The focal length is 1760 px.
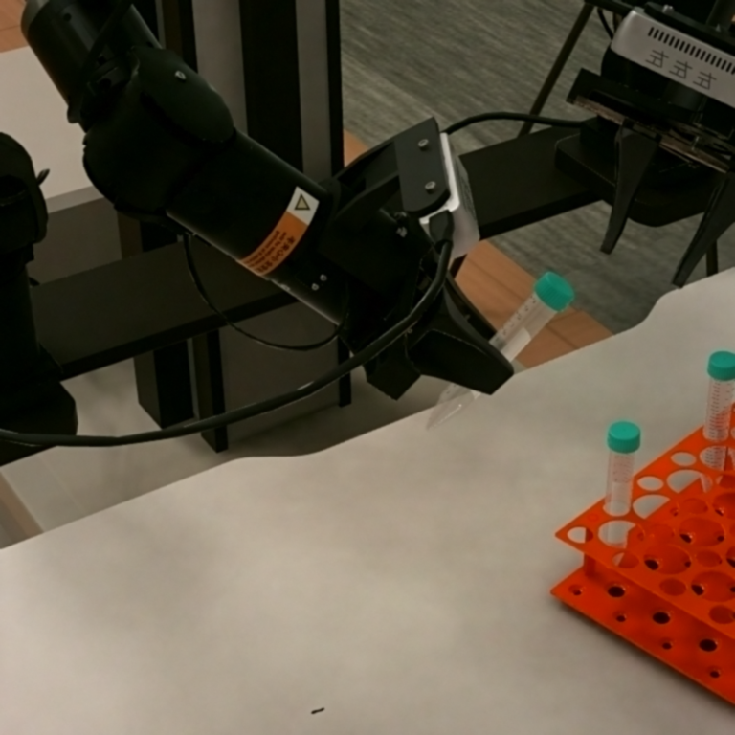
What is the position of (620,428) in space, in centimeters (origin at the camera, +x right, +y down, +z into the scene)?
(15.9, 3.8, 110.7)

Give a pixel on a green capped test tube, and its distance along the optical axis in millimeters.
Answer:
(723, 395), 1176 millimeters

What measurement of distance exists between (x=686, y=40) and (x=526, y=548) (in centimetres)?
39.9

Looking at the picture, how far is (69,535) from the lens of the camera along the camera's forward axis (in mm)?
1216

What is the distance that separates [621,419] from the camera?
4.321 feet

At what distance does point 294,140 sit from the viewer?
145.5 cm

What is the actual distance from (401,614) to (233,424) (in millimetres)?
494

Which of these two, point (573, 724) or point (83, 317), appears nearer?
point (573, 724)

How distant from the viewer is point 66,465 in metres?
1.599

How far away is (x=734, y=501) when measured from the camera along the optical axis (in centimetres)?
121.9

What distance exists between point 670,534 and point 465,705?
20.8cm

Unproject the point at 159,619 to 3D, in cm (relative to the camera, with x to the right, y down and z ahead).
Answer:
(-13.5, 16.4, 114.4)

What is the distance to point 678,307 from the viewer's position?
4.736 ft

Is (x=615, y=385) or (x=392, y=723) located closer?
(x=392, y=723)

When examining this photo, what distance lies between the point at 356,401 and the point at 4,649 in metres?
0.611

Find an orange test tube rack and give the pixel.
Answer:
(650, 600)

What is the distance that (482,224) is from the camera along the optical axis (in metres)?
1.484

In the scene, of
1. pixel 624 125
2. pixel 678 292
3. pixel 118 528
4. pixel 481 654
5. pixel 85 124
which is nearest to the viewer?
pixel 85 124

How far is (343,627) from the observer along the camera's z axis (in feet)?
3.726
